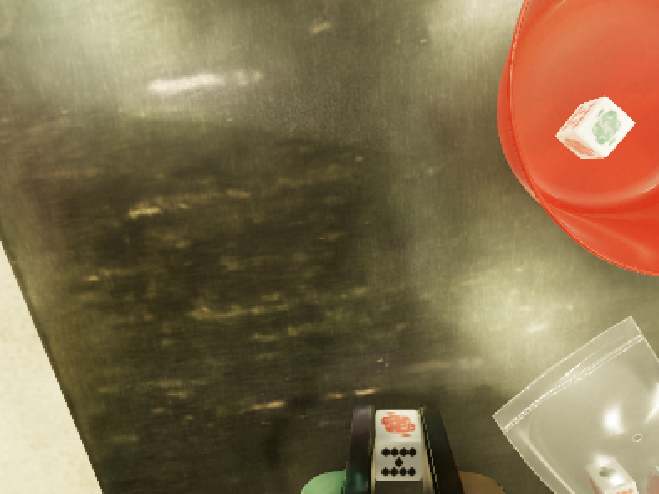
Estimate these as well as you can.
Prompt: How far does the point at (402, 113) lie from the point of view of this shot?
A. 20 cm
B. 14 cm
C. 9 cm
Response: B. 14 cm

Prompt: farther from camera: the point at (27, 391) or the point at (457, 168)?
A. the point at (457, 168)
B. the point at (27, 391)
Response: B. the point at (27, 391)

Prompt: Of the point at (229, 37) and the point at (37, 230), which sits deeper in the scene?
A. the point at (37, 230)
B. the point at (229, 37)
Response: A. the point at (37, 230)

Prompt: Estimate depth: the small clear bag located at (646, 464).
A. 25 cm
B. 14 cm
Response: B. 14 cm

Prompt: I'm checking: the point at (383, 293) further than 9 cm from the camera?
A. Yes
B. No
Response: A. Yes

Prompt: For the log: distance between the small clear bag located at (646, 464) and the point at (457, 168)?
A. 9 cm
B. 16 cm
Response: B. 16 cm

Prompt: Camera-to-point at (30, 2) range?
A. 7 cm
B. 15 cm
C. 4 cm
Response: B. 15 cm

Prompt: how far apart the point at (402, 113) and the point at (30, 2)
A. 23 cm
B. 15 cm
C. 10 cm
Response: B. 15 cm

